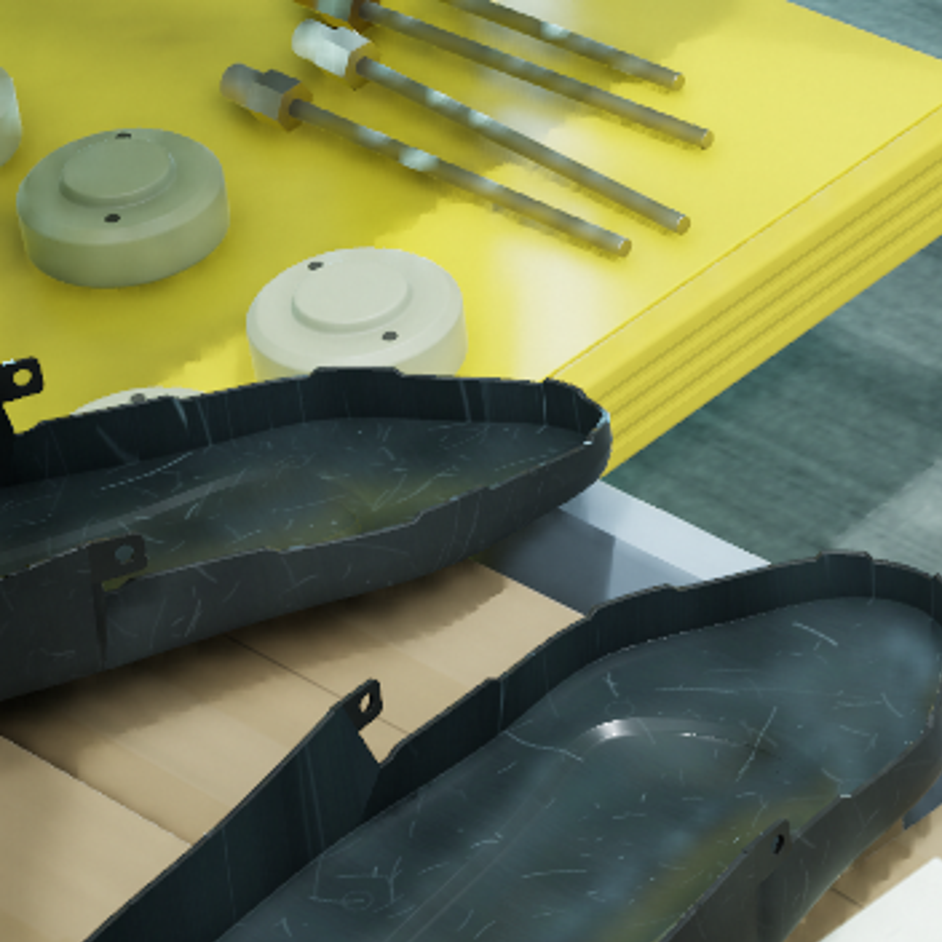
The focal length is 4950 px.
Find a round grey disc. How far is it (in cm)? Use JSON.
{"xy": [89, 228], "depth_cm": 215.5}
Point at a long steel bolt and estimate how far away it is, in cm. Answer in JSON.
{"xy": [675, 84], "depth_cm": 226.1}
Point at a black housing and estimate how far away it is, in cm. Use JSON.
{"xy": [175, 525], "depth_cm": 149.5}
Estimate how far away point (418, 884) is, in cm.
134.1
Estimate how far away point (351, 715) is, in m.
1.34
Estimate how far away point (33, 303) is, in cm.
216.4
